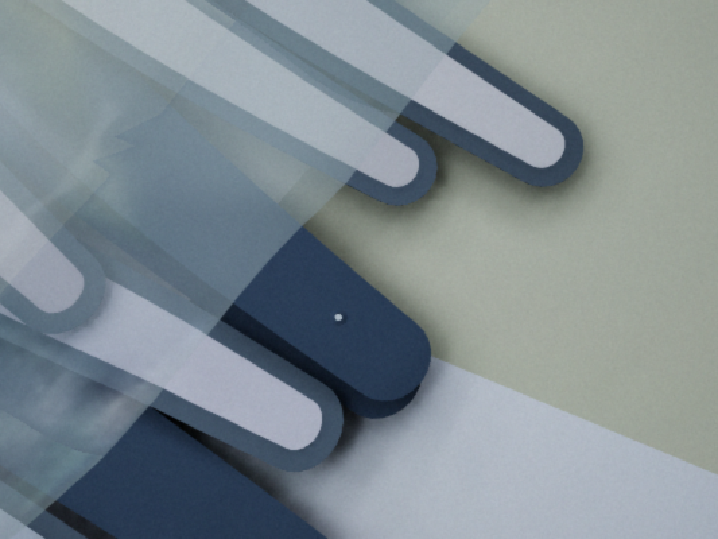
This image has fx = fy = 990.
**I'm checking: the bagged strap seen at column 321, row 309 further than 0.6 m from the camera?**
no

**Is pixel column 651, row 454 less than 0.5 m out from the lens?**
yes

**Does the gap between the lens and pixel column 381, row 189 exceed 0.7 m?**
no

